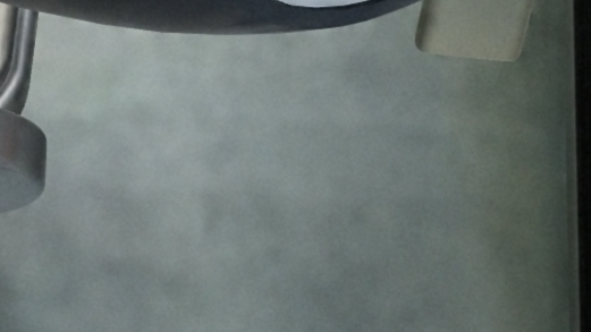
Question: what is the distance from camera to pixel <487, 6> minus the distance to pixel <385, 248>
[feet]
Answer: -1.9 ft.

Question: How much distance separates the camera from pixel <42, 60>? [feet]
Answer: 5.0 ft.

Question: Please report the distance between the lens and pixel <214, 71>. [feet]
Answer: 5.0 ft.

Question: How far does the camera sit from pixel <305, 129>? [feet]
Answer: 5.0 ft.

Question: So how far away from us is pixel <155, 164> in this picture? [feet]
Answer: 5.0 ft.

